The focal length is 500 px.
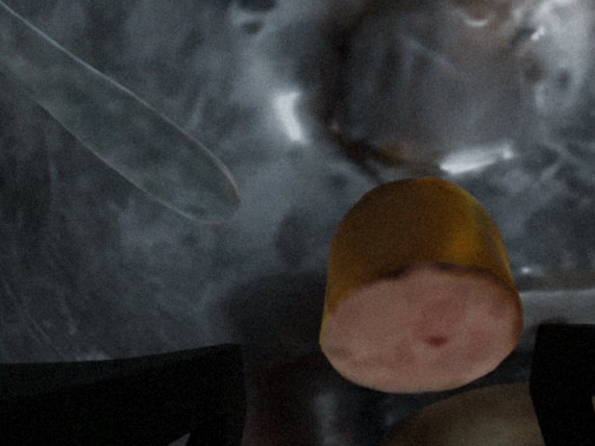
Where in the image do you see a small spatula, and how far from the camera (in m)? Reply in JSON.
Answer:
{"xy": [111, 119], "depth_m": 0.105}

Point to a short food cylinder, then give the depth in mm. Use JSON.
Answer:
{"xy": [384, 298], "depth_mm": 80}

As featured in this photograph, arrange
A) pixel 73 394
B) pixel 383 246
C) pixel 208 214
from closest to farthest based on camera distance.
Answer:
pixel 73 394
pixel 383 246
pixel 208 214

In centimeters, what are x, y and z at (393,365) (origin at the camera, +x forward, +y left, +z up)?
(9.0, -1.8, -2.7)

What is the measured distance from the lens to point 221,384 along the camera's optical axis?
73mm

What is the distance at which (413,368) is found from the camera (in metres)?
0.091

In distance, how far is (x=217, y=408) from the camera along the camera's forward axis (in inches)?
2.76

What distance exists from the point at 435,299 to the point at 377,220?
0.062ft

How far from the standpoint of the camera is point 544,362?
0.076 metres

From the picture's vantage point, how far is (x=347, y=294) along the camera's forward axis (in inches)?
3.22

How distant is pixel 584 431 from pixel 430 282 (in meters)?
0.035

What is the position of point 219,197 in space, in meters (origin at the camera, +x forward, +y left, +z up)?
(0.112, 0.018, 0.006)

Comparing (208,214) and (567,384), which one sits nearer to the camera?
(567,384)

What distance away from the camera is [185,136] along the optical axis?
0.104 m

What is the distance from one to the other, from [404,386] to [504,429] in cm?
4.0

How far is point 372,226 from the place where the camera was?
9.1 centimetres

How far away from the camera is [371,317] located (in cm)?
8.3

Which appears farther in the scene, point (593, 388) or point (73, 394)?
point (593, 388)
